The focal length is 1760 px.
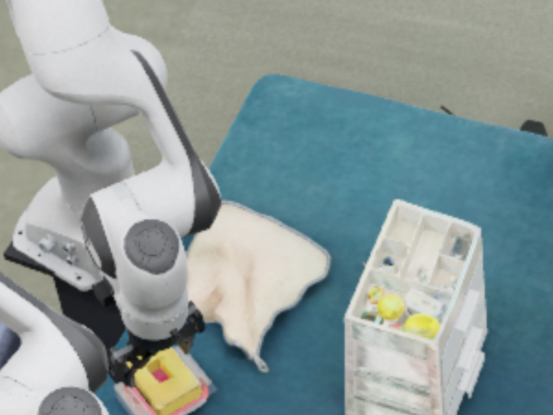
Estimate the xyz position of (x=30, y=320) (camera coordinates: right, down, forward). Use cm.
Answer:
(-27.5, 12.6, 195.5)

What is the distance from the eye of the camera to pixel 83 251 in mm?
2593

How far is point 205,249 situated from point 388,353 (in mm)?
449

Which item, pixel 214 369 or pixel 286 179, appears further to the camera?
pixel 286 179

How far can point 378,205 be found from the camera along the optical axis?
270.4 cm

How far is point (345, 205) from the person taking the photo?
2708mm

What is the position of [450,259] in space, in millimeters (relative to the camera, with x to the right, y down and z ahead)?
(229, 68, 2326)

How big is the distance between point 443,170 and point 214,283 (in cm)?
41.8

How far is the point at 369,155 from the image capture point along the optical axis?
2.768 metres

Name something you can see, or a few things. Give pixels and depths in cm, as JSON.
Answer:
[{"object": "white drawer box", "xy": [417, 404], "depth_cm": 237.0}]

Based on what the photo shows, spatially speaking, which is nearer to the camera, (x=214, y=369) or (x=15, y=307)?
(x=15, y=307)

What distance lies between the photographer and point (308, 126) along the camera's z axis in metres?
2.815

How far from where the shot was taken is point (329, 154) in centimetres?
277.6

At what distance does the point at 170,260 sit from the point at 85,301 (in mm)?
589

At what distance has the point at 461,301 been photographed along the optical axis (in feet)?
7.621

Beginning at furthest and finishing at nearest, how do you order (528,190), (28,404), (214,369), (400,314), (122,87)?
(528,190) > (214,369) > (400,314) > (122,87) > (28,404)

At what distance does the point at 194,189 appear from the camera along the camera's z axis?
2.229 m

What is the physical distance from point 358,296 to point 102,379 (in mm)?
445
